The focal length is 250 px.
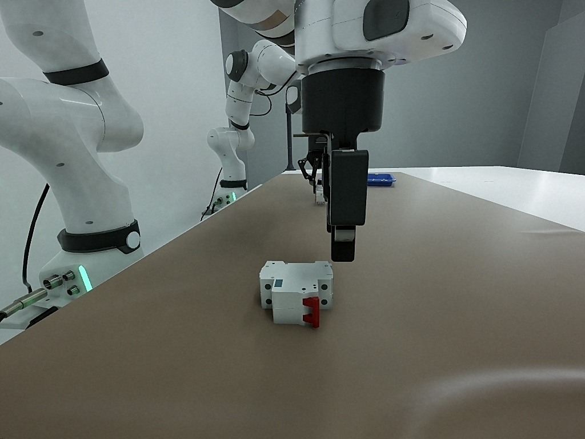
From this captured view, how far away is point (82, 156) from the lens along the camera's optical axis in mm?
409

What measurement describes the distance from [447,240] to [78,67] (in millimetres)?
706

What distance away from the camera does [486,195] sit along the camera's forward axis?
0.837 m

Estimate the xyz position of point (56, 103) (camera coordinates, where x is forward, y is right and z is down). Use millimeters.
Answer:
(368, -347, -170)

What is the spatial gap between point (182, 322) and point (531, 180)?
1501mm

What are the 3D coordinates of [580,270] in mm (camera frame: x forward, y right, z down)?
(336, 387, 68)

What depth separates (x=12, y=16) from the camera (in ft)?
1.179

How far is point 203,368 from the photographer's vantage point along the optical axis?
200 millimetres

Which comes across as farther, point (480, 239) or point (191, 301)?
point (480, 239)

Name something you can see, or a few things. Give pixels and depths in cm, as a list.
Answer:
- blue tray (381, 182): 103.3 cm

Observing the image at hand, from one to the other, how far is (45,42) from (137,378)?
0.503 meters

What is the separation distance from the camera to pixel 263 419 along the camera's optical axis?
0.525ft

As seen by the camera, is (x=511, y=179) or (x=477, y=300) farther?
(x=511, y=179)

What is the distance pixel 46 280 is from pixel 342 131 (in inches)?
23.40

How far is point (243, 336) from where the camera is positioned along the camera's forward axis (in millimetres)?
233

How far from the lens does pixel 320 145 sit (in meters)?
0.689

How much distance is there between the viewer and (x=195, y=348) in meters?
0.220

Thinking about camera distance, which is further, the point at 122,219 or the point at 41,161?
the point at 122,219
